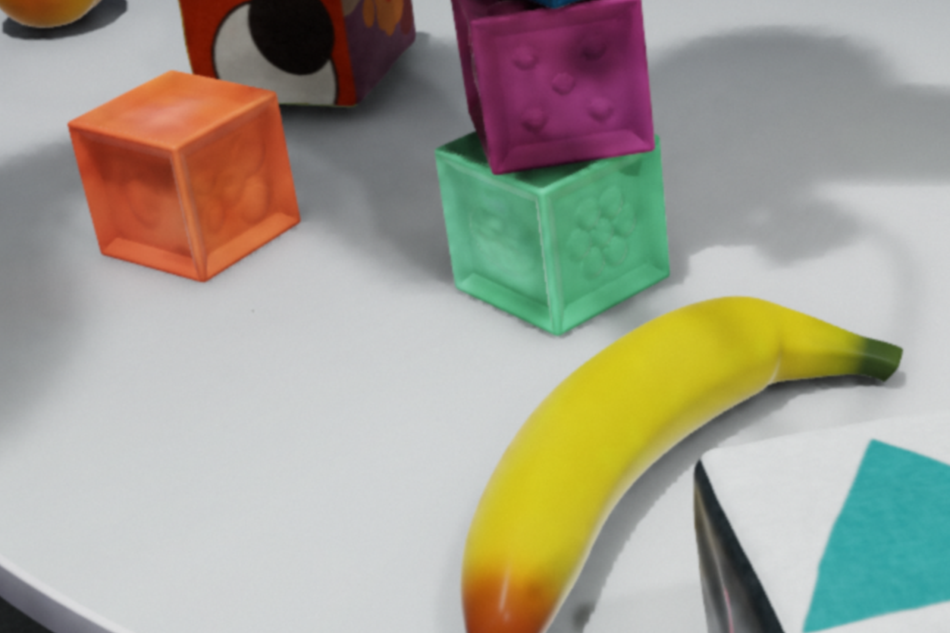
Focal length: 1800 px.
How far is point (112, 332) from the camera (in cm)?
61.9
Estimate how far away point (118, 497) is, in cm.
53.3
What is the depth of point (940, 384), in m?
0.555
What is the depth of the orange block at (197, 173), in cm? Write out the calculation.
Physical span: about 7.5 cm
Edges: (86, 201), (287, 151)
Apparent span = sqrt((287 - 86)^2 + (201 - 151)^2) = 207 px
Distance from the camera = focal length * physical span / apparent span = 1800 * 7.5 / 207 = 65.2 cm
